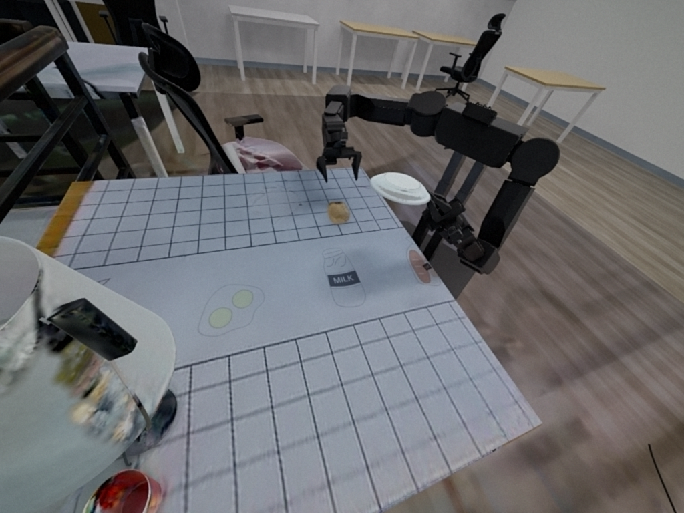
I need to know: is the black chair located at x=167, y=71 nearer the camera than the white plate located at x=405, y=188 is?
No.
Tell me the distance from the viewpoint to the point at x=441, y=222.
669 mm.
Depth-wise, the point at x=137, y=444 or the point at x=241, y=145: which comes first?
The point at x=137, y=444.
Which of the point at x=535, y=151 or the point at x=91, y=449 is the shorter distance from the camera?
The point at x=91, y=449.
